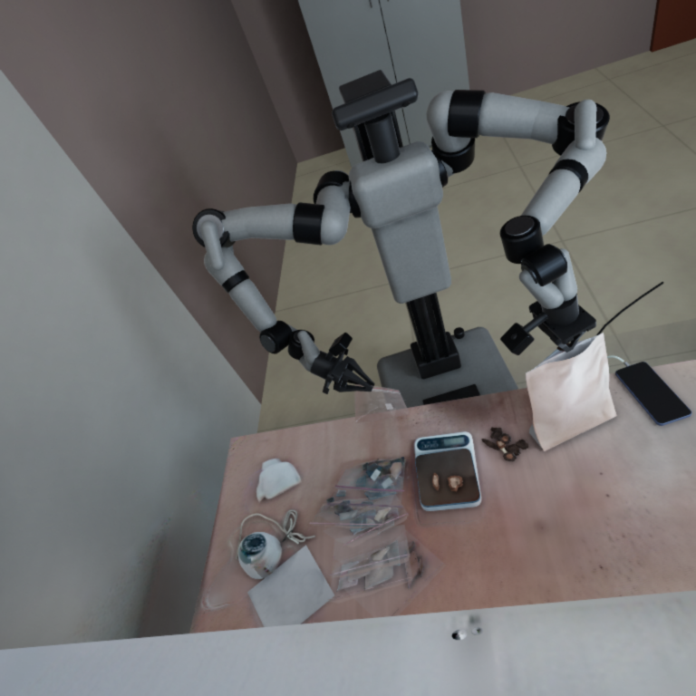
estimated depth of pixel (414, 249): 117.9cm
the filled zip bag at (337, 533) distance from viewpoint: 100.1cm
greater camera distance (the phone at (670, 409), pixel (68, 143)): pixel (68, 143)
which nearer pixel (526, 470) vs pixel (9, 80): pixel (526, 470)
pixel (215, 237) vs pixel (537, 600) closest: pixel (537, 600)
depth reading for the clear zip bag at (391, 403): 109.1cm
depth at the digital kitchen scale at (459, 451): 103.5cm
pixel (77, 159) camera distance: 132.6cm
